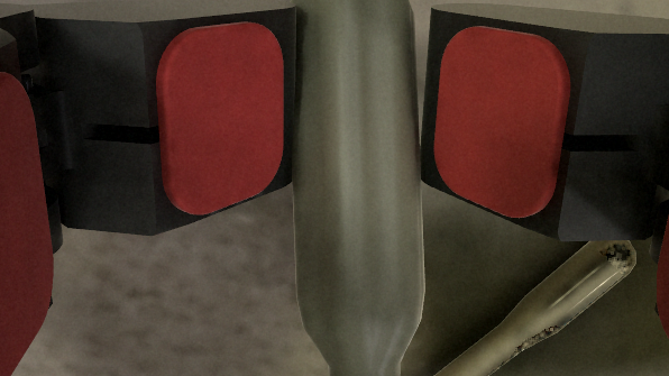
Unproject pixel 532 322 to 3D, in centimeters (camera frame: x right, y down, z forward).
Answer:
(7.5, 5.1, 25.5)

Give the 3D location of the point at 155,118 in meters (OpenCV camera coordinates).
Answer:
(-0.031, -0.012, 0.114)

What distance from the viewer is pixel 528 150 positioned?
0.401 feet

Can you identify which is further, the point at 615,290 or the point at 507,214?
the point at 615,290

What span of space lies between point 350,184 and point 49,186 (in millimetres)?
57

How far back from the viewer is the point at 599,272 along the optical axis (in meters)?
0.25

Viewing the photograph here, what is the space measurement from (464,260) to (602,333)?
0.239 ft

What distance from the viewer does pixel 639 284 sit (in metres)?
0.27

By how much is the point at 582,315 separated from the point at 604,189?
17.4 centimetres

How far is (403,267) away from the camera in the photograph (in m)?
0.14

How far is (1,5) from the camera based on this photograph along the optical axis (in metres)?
0.11

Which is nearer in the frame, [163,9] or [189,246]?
[163,9]

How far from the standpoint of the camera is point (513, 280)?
0.27 m

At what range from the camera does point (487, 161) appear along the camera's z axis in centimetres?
13.1

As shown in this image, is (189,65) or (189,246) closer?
(189,65)

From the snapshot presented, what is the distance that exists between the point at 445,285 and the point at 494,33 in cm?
15.9

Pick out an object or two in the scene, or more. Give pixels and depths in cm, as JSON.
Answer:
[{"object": "silver ratchet handle", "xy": [541, 301], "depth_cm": 25.4}]

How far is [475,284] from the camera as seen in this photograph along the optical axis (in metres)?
0.27
